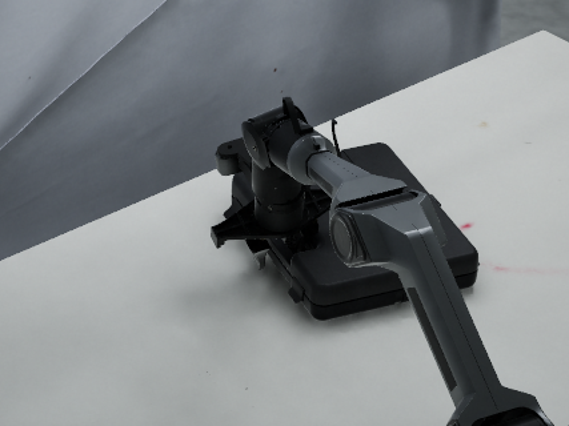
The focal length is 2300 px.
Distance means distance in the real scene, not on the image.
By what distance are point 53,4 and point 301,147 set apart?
1.961 feet

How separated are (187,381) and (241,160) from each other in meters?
0.283

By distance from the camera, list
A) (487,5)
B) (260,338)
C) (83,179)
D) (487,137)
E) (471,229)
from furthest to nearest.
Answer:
(487,5) → (83,179) → (487,137) → (471,229) → (260,338)

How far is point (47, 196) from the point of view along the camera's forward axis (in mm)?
3191

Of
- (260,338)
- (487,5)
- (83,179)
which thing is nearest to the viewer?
(260,338)

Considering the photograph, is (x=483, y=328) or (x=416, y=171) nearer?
(x=483, y=328)

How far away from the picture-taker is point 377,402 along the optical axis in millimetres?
2549

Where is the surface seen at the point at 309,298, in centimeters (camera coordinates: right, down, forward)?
(2.9, 9.9, 266.3)

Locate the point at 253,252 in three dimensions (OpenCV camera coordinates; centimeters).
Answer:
(-3.6, 4.6, 269.3)

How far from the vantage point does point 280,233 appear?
2678mm

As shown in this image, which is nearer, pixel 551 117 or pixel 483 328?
pixel 483 328

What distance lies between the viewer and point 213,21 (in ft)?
10.765

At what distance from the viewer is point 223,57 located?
130.64 inches

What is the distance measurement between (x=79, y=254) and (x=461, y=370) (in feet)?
2.241

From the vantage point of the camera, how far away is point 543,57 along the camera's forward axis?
3.223m

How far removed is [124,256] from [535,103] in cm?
66.2

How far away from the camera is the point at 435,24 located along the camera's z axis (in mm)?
3650

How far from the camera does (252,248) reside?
2.693 m

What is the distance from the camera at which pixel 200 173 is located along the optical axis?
3.388 metres

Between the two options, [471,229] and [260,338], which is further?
[471,229]

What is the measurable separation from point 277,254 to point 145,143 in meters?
0.602

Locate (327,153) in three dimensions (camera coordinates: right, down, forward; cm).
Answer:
(4.6, -6.4, 248.3)

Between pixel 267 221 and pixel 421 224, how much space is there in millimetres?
386
